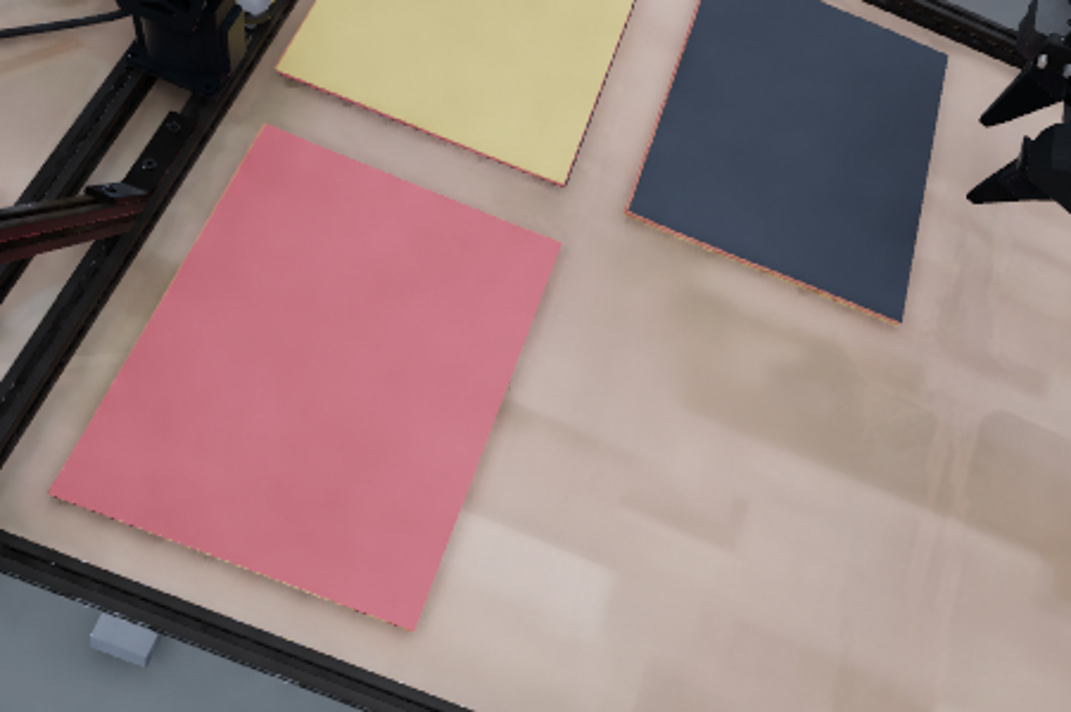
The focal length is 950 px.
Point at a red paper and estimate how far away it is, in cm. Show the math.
Location: (317, 447)
Endpoints: (156, 308), (489, 435)
Apparent size = √((489 − 156)² + (435 − 308)²) = 356 px
Actual size ≈ 22.9 cm
Distance = focal length × actual size ÷ apparent size = 950 × 22.9 ÷ 356 = 61.1 cm
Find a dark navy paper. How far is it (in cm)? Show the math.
Location: (763, 112)
Endpoints: (667, 94), (926, 184)
Apparent size = √((926 − 667)² + (184 − 94)²) = 274 px
Actual size ≈ 22.9 cm
Distance = focal length × actual size ÷ apparent size = 950 × 22.9 ÷ 274 = 79.4 cm
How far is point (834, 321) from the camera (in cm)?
72.2
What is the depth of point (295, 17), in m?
0.728
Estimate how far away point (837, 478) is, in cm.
67.0
